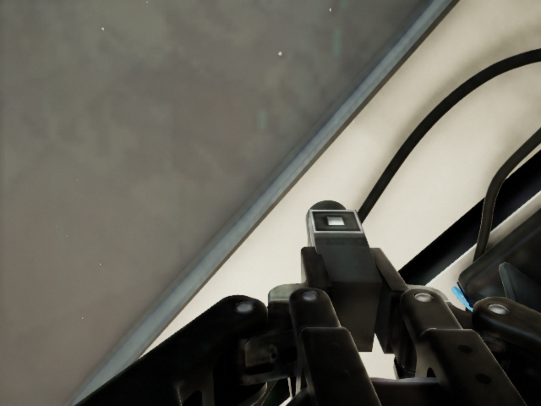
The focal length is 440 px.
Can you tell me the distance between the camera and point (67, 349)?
0.332 metres

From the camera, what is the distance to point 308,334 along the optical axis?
0.098 meters

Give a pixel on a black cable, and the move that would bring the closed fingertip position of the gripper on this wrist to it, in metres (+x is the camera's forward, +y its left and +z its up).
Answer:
(460, 92), offset (0.052, -0.069, 0.080)

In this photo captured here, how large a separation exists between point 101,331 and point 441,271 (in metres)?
0.240

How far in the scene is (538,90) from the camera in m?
0.236

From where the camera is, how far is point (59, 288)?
304 millimetres

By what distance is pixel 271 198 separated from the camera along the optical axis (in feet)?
0.796

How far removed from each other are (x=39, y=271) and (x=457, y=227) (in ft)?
0.921

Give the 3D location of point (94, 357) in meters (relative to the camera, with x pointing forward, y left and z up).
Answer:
(0.335, 0.133, -0.117)

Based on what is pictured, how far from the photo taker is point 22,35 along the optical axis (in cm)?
22.5

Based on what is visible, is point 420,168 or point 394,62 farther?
point 420,168

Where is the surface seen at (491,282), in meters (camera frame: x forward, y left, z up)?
(0.259, -0.129, -0.046)

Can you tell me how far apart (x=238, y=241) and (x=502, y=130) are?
0.161 metres

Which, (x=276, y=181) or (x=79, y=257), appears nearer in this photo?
(x=276, y=181)

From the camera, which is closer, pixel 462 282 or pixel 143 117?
pixel 143 117

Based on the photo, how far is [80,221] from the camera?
27.7cm

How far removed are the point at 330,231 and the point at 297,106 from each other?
9.4 cm

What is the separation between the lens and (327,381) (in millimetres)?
84
